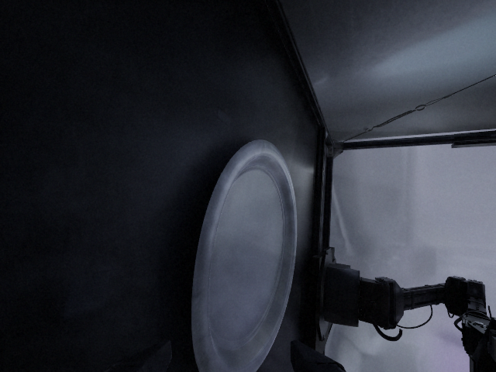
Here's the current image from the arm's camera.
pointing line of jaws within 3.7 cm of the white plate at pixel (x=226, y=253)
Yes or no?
yes
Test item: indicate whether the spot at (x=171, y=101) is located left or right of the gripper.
Left, that's it.
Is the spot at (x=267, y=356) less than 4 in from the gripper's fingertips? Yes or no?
no
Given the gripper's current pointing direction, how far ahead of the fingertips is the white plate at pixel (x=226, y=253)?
10 cm more.
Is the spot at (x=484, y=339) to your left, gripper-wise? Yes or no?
no
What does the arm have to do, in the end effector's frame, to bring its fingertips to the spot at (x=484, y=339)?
The gripper should go 32 cm to the right, 12 cm down and 16 cm forward.
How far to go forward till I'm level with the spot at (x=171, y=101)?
I'd say 5 cm.
